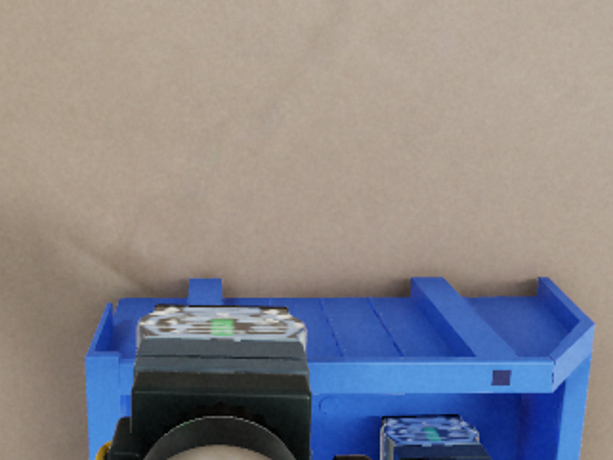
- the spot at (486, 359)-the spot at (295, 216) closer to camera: spot at (486, 359)
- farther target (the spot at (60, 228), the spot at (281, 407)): spot at (60, 228)
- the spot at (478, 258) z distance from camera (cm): 28.5
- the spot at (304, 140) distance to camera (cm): 26.0
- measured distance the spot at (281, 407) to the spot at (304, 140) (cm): 15.4
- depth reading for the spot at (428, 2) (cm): 25.3
